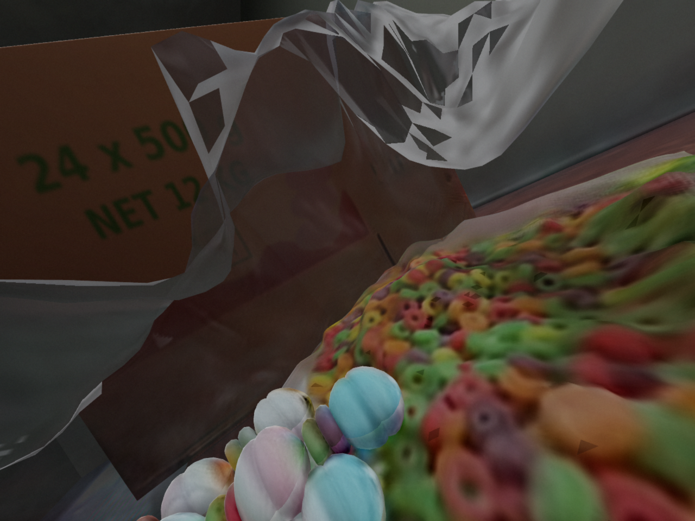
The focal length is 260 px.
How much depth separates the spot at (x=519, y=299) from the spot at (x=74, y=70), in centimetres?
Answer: 17.3 cm.
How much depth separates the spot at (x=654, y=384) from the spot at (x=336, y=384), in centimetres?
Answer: 3.4 cm.
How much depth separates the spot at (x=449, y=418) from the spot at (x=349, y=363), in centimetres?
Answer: 9.5 cm.
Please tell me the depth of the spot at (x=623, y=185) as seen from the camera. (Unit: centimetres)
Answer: 17.7 cm.
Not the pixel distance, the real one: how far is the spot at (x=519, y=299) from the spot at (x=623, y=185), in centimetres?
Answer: 11.3 cm.
